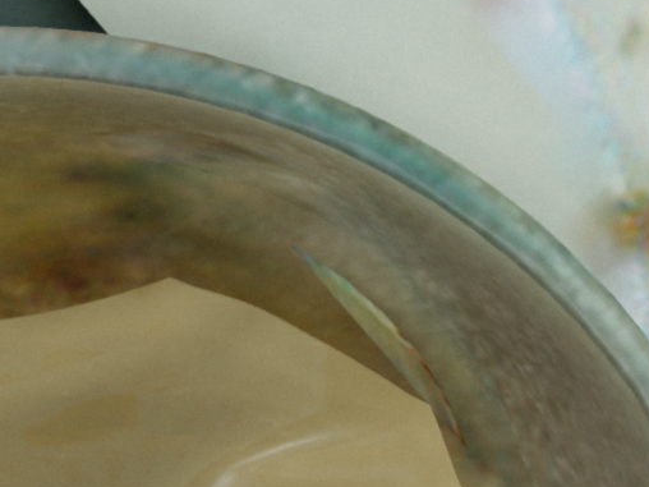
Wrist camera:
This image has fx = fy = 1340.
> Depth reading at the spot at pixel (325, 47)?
21.7 cm
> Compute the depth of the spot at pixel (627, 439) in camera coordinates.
18.9 cm
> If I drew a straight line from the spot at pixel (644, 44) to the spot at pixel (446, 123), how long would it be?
3.5 cm
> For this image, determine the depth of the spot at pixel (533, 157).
22.1 cm
